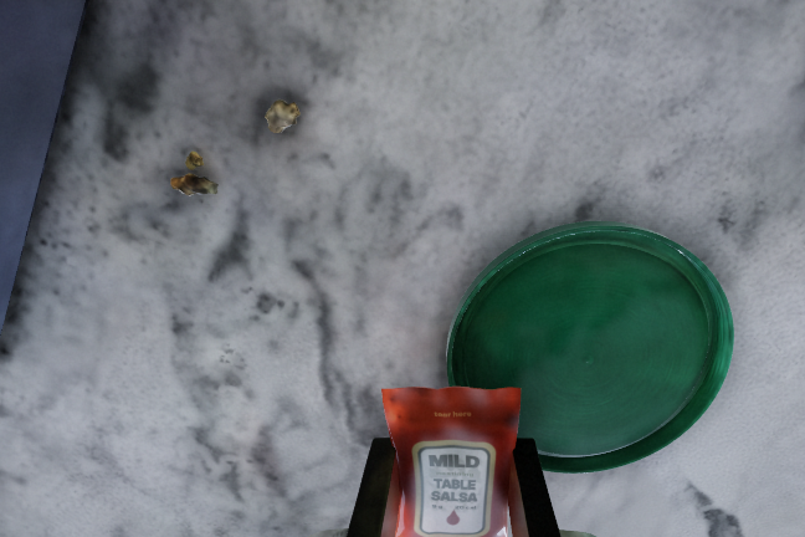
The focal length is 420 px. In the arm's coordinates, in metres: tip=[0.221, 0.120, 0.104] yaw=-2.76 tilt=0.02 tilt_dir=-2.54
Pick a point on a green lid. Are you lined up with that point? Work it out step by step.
Green lid: at (614, 395)
Going straight down, the gripper lands at: (451, 411)
Offset right in the image ~ 0.053 m
Offset up in the image ~ 0.010 m
Image right, in the arm's axes = (cos(yaw), sin(yaw)) = (cos(-2.76), sin(-2.76)) = (-0.928, -0.372)
Image up, in the arm's axes = (-sin(yaw), cos(yaw)) = (0.372, -0.928)
Move = offset right * image right + offset up * image up = 0.053 * (-0.928, -0.372) + 0.010 * (0.372, -0.928) = (-0.045, -0.029) m
Target = tip + move = (0.221, 0.120) + (-0.045, -0.029) = (0.176, 0.091) m
Distance to move = sqrt((-0.045)**2 + (-0.029)**2) = 0.054 m
Lined up (within 0.02 m)? 0.054 >= 0.02, so no
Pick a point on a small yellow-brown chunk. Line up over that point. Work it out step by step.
Small yellow-brown chunk: at (276, 118)
Going straight down, the gripper lands at: (451, 411)
Offset right in the image ~ -0.044 m
Offset up in the image ~ 0.093 m
Image right, in the arm's axes = (cos(yaw), sin(yaw)) = (cos(-2.76), sin(-2.76)) = (-0.928, -0.372)
Image up, in the arm's axes = (-sin(yaw), cos(yaw)) = (0.372, -0.928)
Move = offset right * image right + offset up * image up = -0.044 * (-0.928, -0.372) + 0.093 * (0.372, -0.928) = (0.075, -0.070) m
Target = tip + move = (0.221, 0.120) + (0.075, -0.070) = (0.296, 0.050) m
Distance to move = sqrt(0.075**2 + (-0.070)**2) = 0.103 m
Lined up before moving (within 0.02 m)? 0.103 >= 0.02, so no
